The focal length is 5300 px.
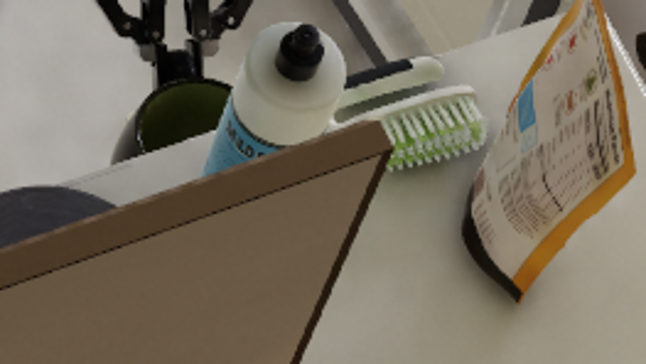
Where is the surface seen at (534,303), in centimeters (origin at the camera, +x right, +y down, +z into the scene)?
(13.1, 7.5, 328.0)

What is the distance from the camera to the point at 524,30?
3.373 meters

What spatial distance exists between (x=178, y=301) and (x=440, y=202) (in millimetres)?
906

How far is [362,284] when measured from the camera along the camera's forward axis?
128.45 inches

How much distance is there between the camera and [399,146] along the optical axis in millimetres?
3279

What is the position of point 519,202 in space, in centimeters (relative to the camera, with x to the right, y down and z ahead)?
(11.9, 1.3, 322.4)

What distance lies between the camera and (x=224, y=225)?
2.349 m

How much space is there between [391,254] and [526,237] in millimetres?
93

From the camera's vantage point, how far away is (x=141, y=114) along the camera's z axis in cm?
340.4

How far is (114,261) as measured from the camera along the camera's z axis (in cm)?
232.6

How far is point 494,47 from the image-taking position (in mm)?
3362

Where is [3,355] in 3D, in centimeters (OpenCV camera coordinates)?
(-14.2, 7.7, 236.3)

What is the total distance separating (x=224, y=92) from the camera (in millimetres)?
3433

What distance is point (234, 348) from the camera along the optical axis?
2497mm
